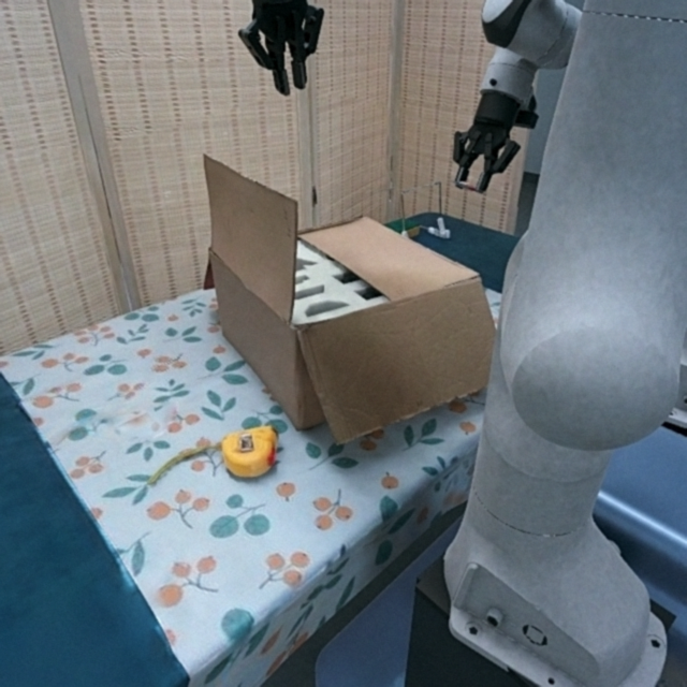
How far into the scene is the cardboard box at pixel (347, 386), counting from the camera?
28.5 inches
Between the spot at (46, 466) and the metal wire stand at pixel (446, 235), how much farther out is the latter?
28.2 inches
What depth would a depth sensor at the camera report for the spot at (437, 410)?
33.4 inches
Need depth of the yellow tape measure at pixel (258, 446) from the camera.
28.7 inches
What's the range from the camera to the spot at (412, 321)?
30.7 inches
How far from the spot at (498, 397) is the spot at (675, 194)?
8.7 inches
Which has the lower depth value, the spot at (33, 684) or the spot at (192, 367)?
the spot at (33, 684)
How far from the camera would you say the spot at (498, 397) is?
18.9 inches
